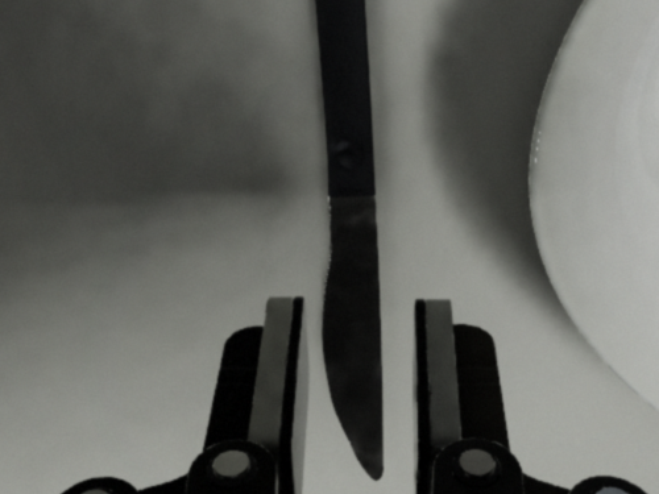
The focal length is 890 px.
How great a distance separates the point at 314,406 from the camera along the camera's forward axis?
270 millimetres

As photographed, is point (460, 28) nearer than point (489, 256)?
Yes

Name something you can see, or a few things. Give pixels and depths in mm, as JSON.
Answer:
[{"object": "black handled knife", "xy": [340, 36], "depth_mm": 197}]

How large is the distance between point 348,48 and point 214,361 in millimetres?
106

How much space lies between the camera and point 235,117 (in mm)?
214

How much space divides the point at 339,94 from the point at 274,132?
0.020m

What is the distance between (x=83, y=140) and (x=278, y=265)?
59 millimetres

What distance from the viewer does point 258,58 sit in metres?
0.205

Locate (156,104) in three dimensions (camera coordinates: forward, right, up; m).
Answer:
(0.214, -0.041, 0.034)

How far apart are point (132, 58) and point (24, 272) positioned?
0.072 metres

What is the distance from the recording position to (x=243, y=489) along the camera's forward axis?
0.401 feet

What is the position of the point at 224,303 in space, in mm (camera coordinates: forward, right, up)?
(248, -29, -16)

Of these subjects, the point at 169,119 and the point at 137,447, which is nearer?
the point at 169,119

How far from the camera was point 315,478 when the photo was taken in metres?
0.289

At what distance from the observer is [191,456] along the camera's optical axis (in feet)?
0.935

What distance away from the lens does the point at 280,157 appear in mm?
220

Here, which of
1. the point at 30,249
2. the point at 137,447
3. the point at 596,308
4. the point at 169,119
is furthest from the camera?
the point at 137,447

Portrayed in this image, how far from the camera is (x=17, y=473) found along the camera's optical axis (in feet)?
0.961
